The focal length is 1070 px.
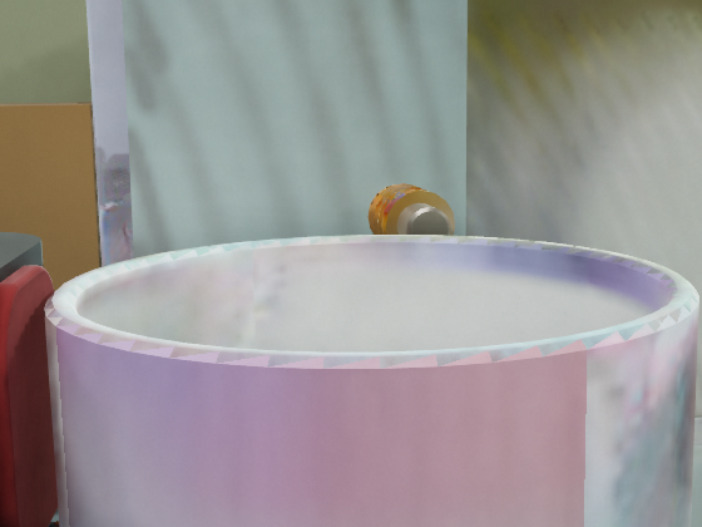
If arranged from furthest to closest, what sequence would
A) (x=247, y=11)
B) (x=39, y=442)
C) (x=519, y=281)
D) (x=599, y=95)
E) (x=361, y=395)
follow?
(x=599, y=95) > (x=247, y=11) > (x=519, y=281) > (x=39, y=442) > (x=361, y=395)

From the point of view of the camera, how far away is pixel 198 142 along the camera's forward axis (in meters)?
0.222

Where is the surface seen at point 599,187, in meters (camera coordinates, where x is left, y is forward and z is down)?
(-0.062, 0.264, -0.019)

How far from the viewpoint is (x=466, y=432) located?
10.8 cm

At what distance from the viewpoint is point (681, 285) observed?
14.0 cm

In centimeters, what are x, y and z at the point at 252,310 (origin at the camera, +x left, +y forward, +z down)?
(1.7, 18.5, 0.8)

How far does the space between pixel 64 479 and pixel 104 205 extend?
118.9cm

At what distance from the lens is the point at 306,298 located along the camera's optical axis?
188mm

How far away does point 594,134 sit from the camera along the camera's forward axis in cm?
26.2

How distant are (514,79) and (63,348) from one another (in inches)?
6.21

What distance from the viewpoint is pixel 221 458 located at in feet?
0.364

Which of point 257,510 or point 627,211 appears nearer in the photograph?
point 257,510

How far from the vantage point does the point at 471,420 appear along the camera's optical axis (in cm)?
10.8

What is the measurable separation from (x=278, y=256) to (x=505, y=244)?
39mm

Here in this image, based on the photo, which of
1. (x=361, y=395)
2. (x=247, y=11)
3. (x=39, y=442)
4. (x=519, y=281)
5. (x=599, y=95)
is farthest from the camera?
(x=599, y=95)

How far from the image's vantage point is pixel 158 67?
8.57 inches

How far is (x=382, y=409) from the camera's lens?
0.350 feet

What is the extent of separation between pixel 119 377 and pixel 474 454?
0.128 feet

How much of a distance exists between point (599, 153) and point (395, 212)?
7.4 centimetres

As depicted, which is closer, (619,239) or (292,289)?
(292,289)

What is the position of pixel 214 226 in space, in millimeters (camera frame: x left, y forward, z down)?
(28, 225, -8)

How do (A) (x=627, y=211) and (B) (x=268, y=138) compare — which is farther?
(A) (x=627, y=211)

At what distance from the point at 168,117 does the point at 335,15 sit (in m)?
0.040
